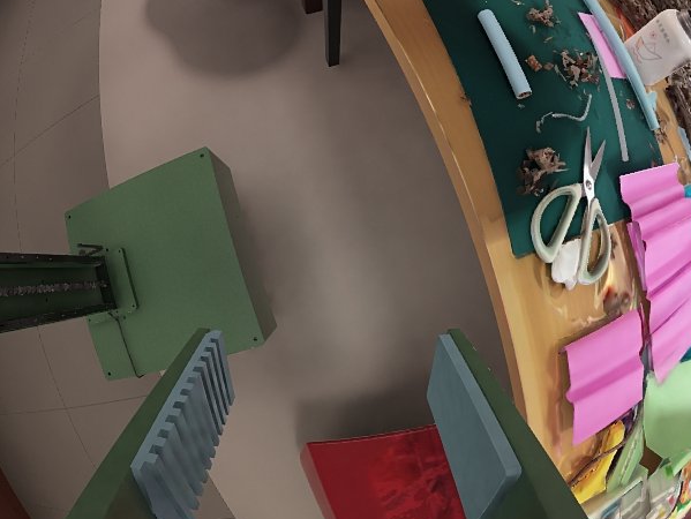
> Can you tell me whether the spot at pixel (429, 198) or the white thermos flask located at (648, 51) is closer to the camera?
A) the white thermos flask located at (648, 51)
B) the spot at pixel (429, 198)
A
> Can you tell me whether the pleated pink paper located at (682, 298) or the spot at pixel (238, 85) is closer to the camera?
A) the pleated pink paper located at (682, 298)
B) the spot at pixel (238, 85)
A
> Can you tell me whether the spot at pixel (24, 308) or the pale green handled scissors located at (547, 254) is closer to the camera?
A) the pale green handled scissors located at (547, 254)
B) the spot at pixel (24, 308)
A
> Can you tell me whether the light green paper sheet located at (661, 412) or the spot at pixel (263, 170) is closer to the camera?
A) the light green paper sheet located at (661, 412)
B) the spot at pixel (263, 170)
A
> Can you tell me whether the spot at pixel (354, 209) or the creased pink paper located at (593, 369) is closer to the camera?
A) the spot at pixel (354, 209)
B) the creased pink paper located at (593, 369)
B
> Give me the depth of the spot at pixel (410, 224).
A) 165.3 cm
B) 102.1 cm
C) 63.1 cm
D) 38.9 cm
B
